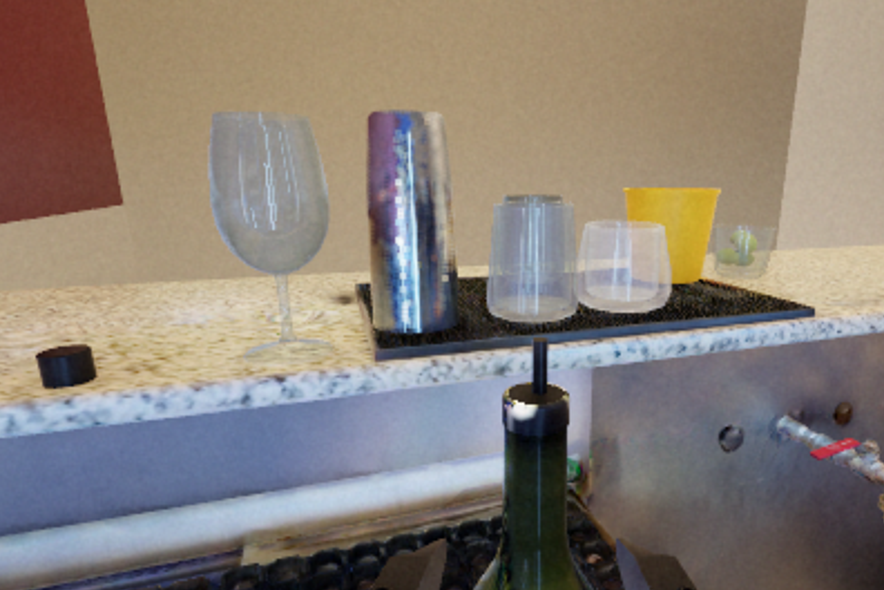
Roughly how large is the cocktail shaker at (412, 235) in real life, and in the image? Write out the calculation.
True size ≈ 18.0 cm
Endpoints: (407, 109), (416, 332)
Size in the image = √((416 - 407)² + (332 - 109)²) = 223 px
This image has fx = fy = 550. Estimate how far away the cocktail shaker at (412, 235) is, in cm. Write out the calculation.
Depth = focal length × true size / size in the image = 550 × 18.0 / 223 = 44.4 cm
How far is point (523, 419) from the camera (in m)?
0.213
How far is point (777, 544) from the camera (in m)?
0.842
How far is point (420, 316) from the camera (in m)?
0.475
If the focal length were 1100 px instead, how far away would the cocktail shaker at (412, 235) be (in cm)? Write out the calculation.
Depth = focal length × true size / size in the image = 1100 × 18.0 / 223 = 88.8 cm
